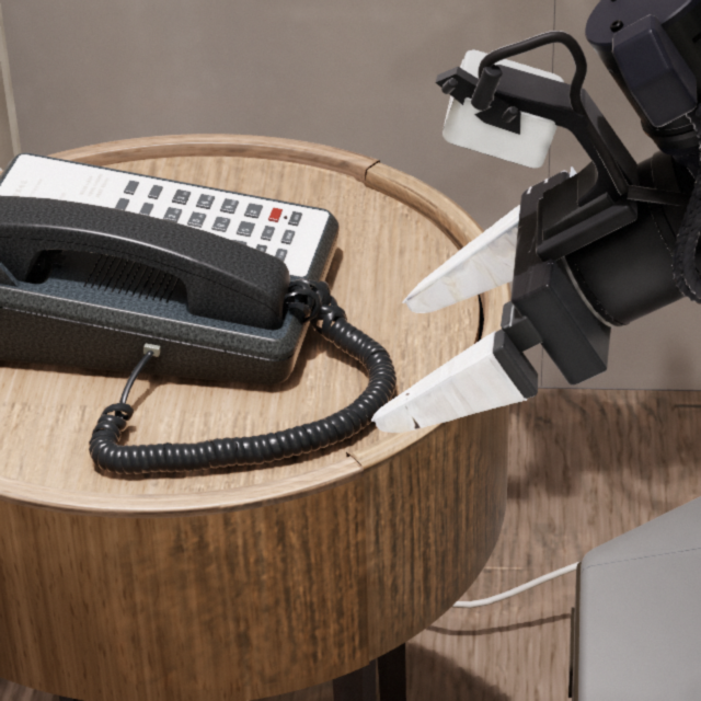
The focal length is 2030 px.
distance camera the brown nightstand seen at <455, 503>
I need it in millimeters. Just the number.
1187
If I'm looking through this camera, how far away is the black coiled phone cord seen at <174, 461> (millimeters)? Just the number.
1111
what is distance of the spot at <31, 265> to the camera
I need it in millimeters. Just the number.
1187
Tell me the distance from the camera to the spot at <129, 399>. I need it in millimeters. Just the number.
1177
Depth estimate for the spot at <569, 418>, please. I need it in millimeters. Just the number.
2057
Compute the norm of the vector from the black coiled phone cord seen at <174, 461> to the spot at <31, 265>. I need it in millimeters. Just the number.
161
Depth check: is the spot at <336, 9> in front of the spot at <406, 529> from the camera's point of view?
no
